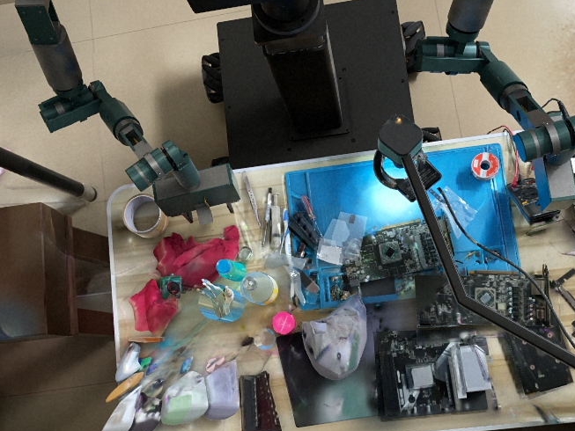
2 ft — is the mainboard at pixel (426, 361) closer than that to the camera?
(1) No
(2) Yes
Answer: 1
Depth estimate for point (307, 65), please.
(1) 15 ft
(2) 5 ft
(3) 9 ft
(4) 25 ft
Answer: 2
Is point (159, 307) nearer than 2 ft to the camera or not?
(1) Yes
(2) No
Answer: 2
